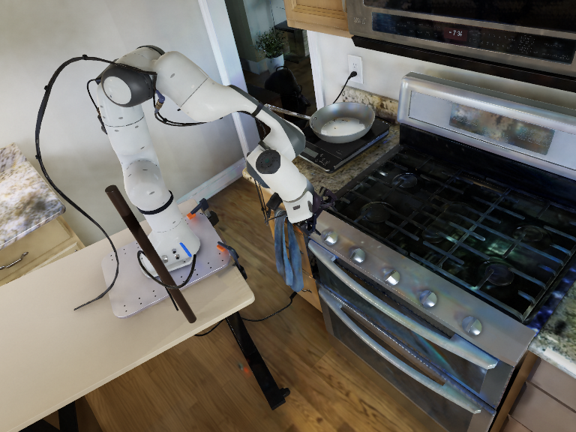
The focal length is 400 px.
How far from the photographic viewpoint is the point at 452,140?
4.759ft

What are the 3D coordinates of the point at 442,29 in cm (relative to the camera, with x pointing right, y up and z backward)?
(36.9, 44.4, -95.8)

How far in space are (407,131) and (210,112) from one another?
0.887 metres

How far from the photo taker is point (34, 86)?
6.691 ft

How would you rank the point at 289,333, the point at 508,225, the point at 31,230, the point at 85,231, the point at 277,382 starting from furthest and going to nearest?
1. the point at 85,231
2. the point at 289,333
3. the point at 277,382
4. the point at 31,230
5. the point at 508,225

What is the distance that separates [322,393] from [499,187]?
119.4 centimetres

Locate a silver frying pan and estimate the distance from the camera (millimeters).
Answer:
[334,121], 1739 millimeters

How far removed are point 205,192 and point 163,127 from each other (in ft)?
2.051

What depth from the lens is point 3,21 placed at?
1.851m

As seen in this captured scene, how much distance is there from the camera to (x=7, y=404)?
45.39 inches

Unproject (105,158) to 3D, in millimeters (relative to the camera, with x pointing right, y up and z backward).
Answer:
(-1110, 349, -2444)

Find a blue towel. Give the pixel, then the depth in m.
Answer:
[292, 279], 1.847 m

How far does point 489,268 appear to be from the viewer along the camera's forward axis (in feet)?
3.794

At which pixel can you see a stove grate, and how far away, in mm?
(385, 241), 1260 mm

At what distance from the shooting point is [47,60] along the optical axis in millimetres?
2031

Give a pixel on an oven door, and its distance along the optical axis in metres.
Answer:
[370,349], 1.627 metres

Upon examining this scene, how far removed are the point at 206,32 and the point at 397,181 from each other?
5.661 feet

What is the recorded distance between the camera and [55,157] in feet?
7.385

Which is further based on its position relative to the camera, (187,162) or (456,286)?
(187,162)

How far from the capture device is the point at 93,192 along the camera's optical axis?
2483 millimetres

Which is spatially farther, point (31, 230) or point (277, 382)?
point (277, 382)
